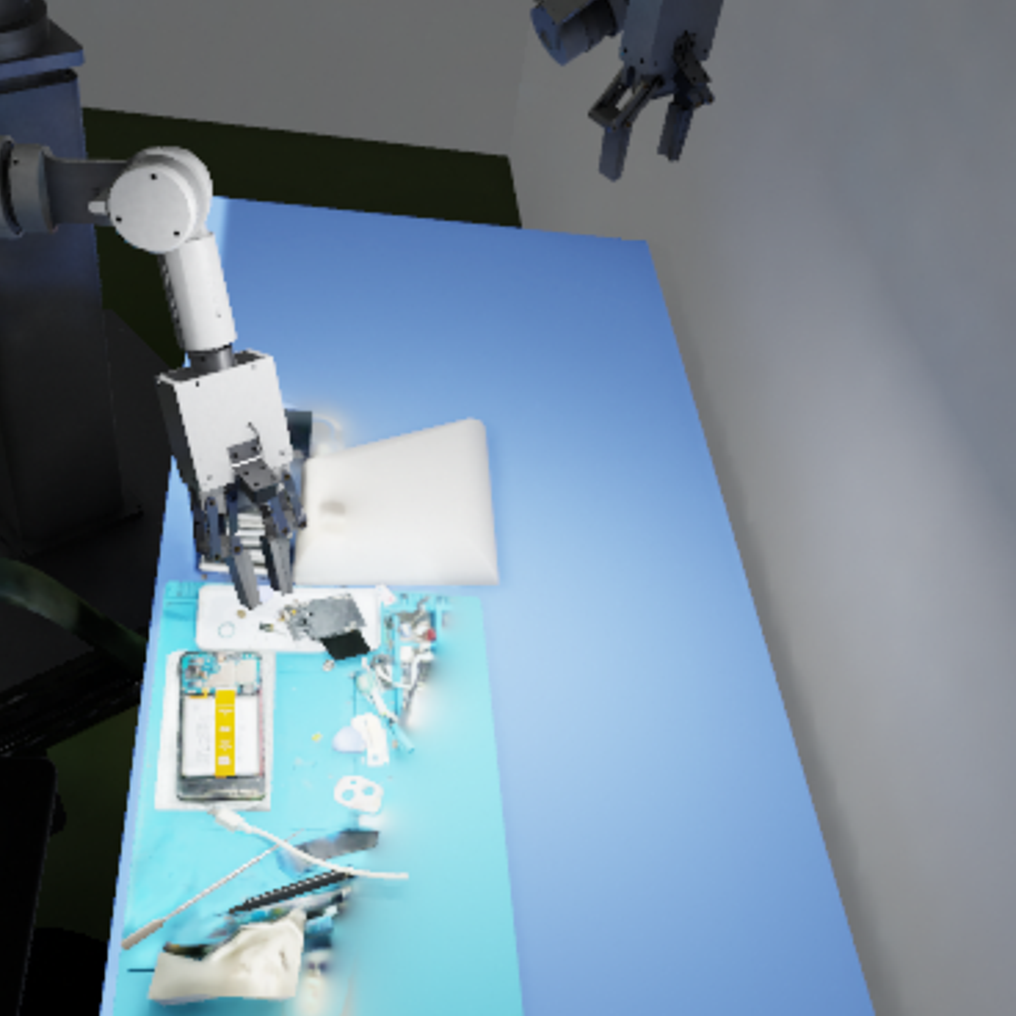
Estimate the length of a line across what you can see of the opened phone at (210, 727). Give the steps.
Physical size ≈ 7.3 cm
Edges: (176, 727), (264, 727)
Apparent size = 264 - 176 = 88 px
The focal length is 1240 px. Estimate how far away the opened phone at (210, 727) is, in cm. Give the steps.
Distance = focal length * physical size / apparent size = 1240 * 7.3 / 88 = 102.9 cm
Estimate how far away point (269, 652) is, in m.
1.130
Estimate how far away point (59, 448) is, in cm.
149.9
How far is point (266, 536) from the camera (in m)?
1.119
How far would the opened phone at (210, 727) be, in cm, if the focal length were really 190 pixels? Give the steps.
Distance = focal length * physical size / apparent size = 190 * 7.3 / 88 = 15.8 cm
